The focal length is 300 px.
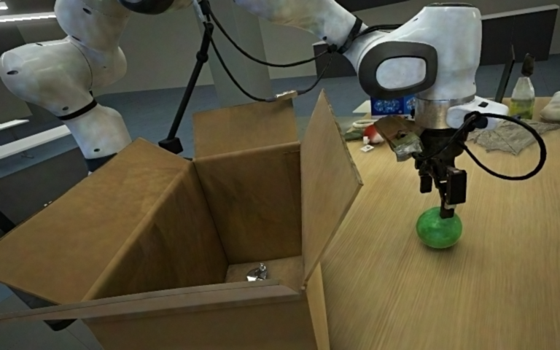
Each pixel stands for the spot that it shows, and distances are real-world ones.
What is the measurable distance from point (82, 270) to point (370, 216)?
2.007ft

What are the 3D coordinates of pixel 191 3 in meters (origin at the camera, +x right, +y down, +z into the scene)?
(-0.150, -0.292, 0.511)

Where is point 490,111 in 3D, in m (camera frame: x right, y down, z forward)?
(0.308, -0.092, 0.441)

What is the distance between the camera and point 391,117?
550mm

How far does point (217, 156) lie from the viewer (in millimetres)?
557

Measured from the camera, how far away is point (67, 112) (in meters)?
0.623

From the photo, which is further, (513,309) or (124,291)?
(513,309)

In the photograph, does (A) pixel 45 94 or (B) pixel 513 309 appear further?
(A) pixel 45 94

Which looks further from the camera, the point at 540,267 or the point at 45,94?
the point at 45,94

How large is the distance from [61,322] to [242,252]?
13.18 inches

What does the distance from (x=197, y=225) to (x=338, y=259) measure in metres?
0.302

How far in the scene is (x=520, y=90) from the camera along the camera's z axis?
997 mm

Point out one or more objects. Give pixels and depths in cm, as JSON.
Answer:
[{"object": "round green fruit", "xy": [450, 232], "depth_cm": 57.1}, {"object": "spray bottle", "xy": [526, 100], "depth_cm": 99.5}]

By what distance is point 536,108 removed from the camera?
3.730ft

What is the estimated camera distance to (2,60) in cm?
54.2

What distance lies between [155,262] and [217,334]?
164 millimetres

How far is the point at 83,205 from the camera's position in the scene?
0.365 metres

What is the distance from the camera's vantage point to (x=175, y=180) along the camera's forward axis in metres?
0.491
